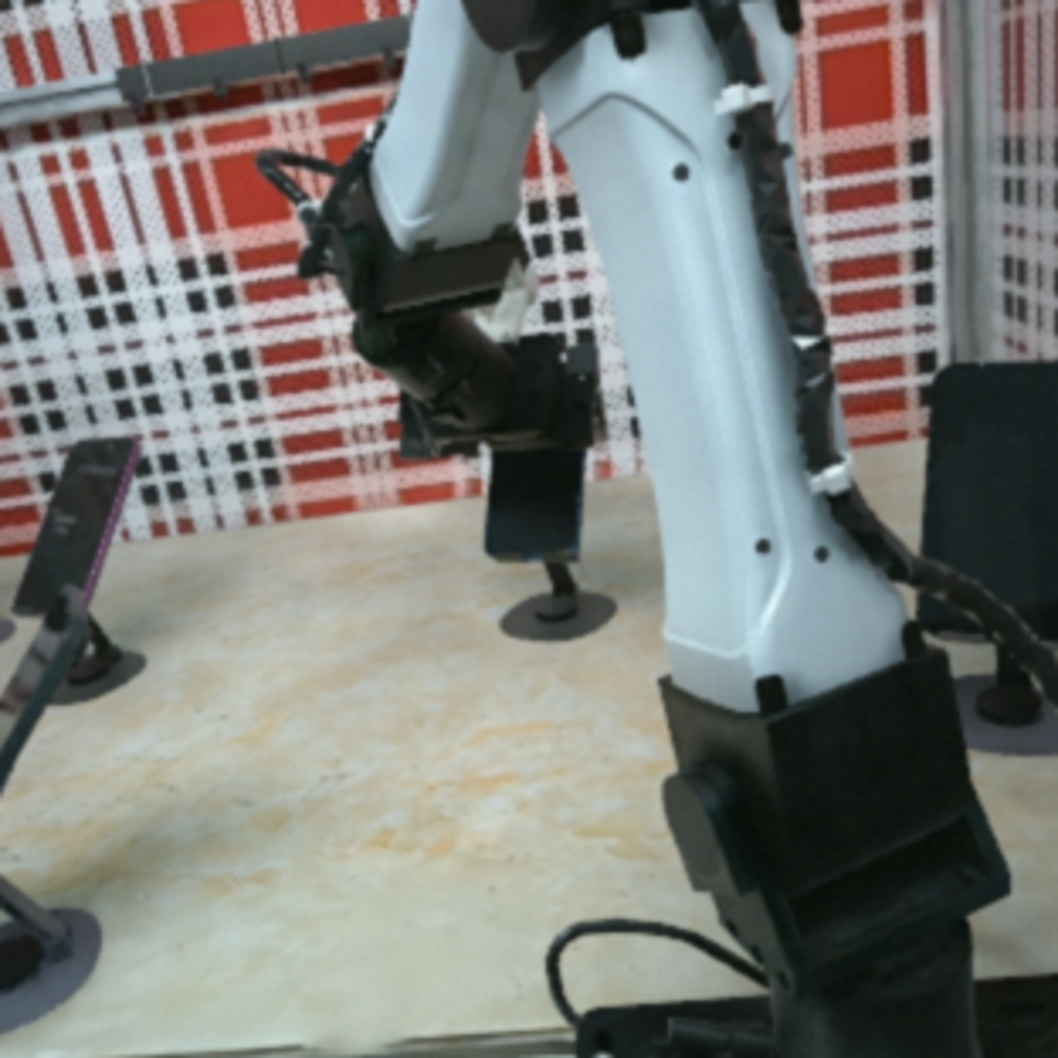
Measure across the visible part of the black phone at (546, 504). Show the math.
Actual size: about 7.1 cm
Opposite edges: (488, 501), (582, 507)
Size in pixels = sqrt((582 - 488)^2 + (507 - 501)^2) = 94 px
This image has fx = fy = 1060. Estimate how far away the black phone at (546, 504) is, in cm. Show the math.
Depth = focal length * actual size / size in pixels = 1060 * 7.1 / 94 = 80.1 cm
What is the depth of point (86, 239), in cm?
109.4
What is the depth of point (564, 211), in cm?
106.0
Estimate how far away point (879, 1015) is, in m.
0.31
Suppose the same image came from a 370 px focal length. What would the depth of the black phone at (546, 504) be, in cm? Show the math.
Depth = focal length * actual size / size in pixels = 370 * 7.1 / 94 = 27.9 cm
